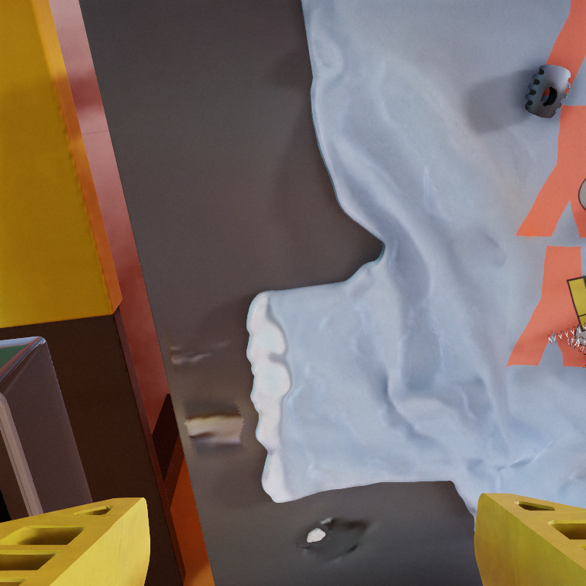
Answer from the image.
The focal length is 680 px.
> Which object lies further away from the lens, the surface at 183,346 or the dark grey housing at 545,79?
The surface at 183,346.
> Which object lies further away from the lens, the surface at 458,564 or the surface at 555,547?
The surface at 458,564.
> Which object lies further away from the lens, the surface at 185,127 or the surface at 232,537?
The surface at 232,537.
